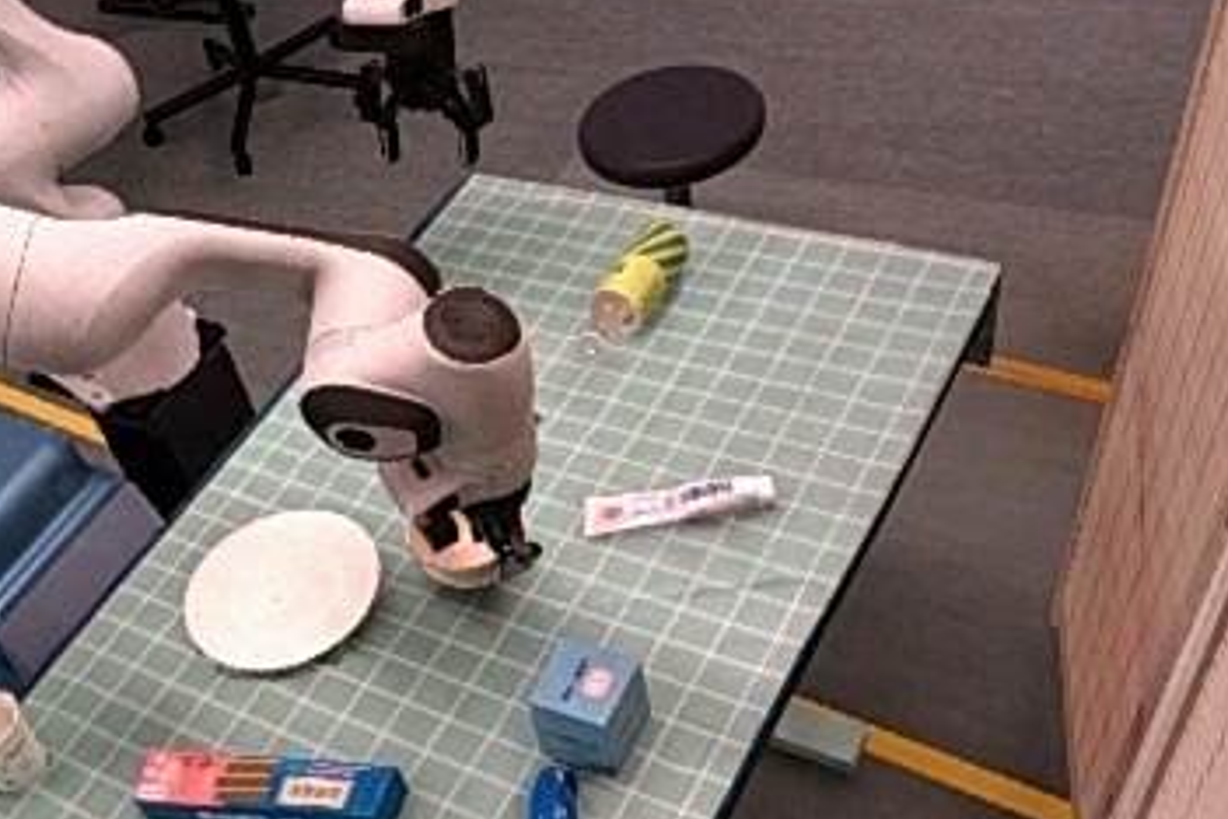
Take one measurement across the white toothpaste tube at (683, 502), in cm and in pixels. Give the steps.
Physical size ~ 16.7 cm
Edges: (584, 517), (754, 492)
Apparent size = sqrt((754 - 584)**2 + (517 - 492)**2) = 172 px
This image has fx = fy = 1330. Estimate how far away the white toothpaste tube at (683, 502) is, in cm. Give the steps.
Distance from the camera = focal length * physical size / apparent size = 1330 * 16.7 / 172 = 129.1 cm
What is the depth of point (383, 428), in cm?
98.3
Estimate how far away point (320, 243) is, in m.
1.032
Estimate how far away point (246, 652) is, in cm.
130.7
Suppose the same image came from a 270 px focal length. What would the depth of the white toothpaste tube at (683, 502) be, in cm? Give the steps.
Distance from the camera = focal length * physical size / apparent size = 270 * 16.7 / 172 = 26.2 cm
